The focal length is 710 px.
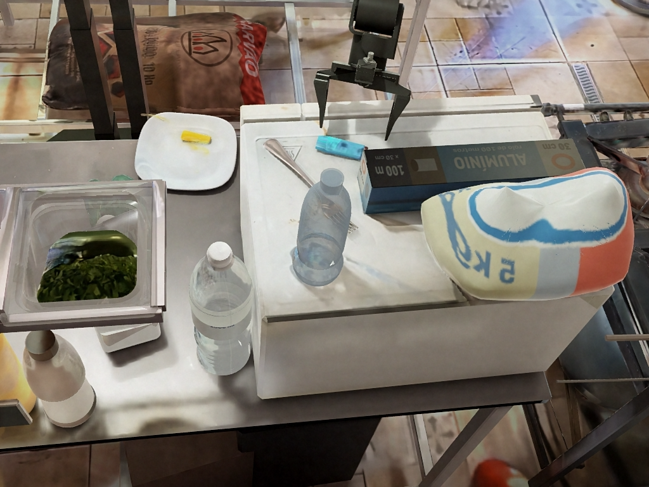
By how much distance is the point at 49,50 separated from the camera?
8.241 feet

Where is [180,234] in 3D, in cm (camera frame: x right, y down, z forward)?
(-27.4, -1.6, 135.5)

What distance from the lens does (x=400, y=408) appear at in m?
1.210

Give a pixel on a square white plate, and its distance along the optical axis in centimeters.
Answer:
(199,169), 143.9 centimeters

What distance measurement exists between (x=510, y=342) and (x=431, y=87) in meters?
2.013

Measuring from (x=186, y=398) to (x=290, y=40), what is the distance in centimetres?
196.4

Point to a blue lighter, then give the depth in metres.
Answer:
(341, 150), 1.103 metres

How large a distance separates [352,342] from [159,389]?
36.1 centimetres

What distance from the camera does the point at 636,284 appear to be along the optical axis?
152.9 centimetres

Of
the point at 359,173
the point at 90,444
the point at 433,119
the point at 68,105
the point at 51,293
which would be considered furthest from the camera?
the point at 68,105

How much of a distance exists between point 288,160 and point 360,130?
138 mm

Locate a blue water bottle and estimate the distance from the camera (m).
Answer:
(320, 253), 0.903 m

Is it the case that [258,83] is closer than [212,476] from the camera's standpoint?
No

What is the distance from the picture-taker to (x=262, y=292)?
96.9 cm

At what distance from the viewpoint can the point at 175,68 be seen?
239.6 centimetres

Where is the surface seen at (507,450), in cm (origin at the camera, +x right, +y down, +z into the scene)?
(55.0, 62.1, 214.3)

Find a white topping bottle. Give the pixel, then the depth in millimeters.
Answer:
(78,401), 1079 millimeters

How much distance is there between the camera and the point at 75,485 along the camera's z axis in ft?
6.445

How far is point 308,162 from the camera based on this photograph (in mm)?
1099

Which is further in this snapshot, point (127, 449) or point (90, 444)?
point (90, 444)

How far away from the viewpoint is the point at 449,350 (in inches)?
43.89

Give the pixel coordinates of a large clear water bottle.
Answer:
(206, 295)

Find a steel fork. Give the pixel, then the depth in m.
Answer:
(277, 149), 1.098 m
